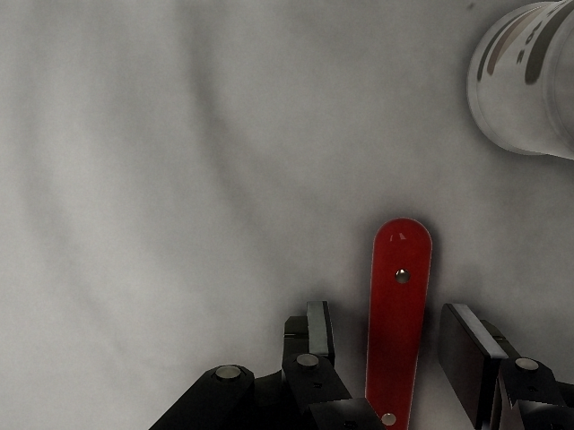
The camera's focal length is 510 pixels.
I'm checking: pixel (185, 62) further than 22 cm from the camera? no
How far into the scene is pixel (504, 154), counting from the camera? Tell me briefly. About 15.3 cm from the camera.
Where along the depth axis is pixel (158, 396), counting from the camera? Tell me briefly. Somewhere near 17.4 cm.
Quick one: pixel (344, 347) or pixel (241, 388), which is farther out from the camera? Tell me briefly. Pixel (344, 347).
How much distance lies between pixel (158, 396) and pixel (344, 347), point to point? Tell me briefly. About 6.5 cm.
distance from camera to pixel (477, 305)? Tell me briefly. It's 16.5 cm away.
Is pixel (369, 79) at less than 36 cm from the camera? yes
